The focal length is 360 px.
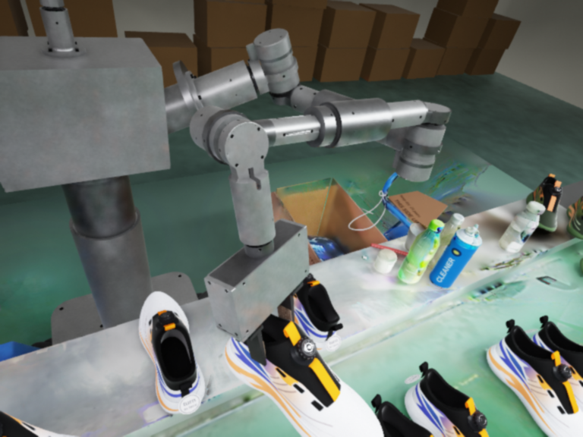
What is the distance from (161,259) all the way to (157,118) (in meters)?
1.345

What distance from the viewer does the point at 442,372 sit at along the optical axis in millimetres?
851

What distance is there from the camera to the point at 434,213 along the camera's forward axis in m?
1.577

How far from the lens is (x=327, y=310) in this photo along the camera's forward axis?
79.7 cm

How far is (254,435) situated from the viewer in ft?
2.272

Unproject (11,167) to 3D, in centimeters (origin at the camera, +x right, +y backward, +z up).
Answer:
(-48.9, -62.6, 8.9)

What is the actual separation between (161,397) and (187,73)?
0.627 meters

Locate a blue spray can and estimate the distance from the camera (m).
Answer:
[459,253], 0.914 m

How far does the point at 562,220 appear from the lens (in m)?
1.361

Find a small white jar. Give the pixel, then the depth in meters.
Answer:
(386, 255), 0.996 meters

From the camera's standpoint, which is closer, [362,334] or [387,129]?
[387,129]

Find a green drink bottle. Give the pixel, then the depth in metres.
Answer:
[417,258], 0.931 metres

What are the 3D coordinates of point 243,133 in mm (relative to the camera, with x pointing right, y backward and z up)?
(-48, -361, 85)

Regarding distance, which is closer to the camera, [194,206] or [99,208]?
[99,208]

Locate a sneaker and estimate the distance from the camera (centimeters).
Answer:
(538, 369), 77.6 centimeters

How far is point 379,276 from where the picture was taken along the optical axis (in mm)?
1002

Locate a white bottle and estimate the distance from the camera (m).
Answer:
(528, 221), 1.083 m

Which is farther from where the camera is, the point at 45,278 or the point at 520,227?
the point at 45,278

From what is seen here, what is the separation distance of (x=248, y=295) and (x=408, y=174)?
1.196ft

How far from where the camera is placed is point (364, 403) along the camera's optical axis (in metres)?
0.529

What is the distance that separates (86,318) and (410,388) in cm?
109.9

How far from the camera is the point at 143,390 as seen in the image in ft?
2.257
